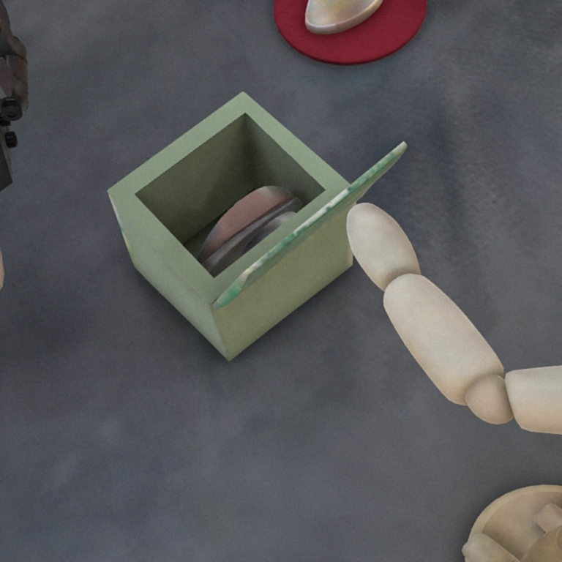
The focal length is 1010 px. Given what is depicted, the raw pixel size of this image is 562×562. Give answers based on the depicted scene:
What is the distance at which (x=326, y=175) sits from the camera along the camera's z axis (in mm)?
456

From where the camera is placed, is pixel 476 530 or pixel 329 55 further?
pixel 329 55

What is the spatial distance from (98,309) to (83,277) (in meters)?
0.021

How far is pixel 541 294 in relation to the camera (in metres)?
0.503

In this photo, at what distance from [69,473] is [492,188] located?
258mm

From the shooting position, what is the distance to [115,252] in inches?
20.57

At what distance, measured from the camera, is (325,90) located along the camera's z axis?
564 mm

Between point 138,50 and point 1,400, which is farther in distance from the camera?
point 138,50

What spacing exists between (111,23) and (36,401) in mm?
234

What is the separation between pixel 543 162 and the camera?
538 millimetres

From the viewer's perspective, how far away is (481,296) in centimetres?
50.4

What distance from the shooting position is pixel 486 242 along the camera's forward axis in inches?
20.36

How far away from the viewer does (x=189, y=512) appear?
460mm

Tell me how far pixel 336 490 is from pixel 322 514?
1.3 centimetres

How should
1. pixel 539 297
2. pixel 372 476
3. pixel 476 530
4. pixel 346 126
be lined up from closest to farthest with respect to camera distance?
pixel 476 530 < pixel 372 476 < pixel 539 297 < pixel 346 126

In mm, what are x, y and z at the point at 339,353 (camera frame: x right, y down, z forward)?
(29, 35, 493)

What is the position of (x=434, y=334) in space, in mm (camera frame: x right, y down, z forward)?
(33, 12, 220)
